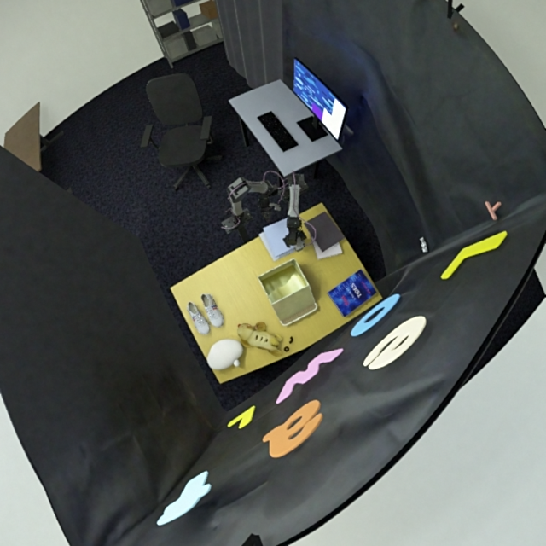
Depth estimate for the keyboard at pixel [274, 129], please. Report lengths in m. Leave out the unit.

2.04

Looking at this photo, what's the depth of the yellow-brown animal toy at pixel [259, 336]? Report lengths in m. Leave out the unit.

1.72

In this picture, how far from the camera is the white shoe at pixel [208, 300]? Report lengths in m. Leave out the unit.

1.83

